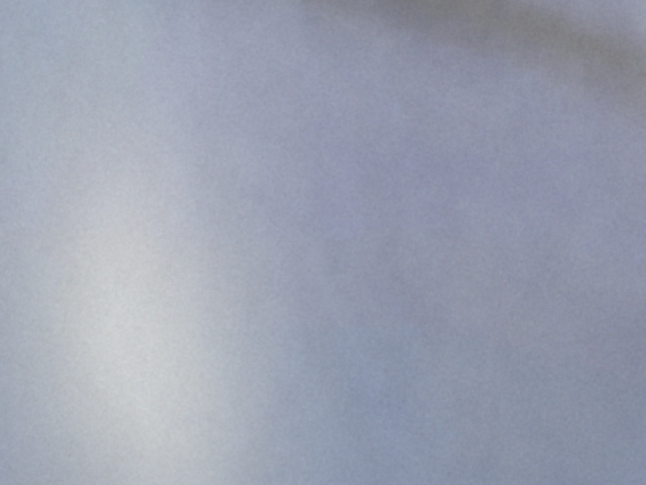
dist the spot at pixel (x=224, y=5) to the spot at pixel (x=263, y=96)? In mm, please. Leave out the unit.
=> 6
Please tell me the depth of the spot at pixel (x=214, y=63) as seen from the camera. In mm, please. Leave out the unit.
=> 74
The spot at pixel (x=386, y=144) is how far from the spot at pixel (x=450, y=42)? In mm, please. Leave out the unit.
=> 8
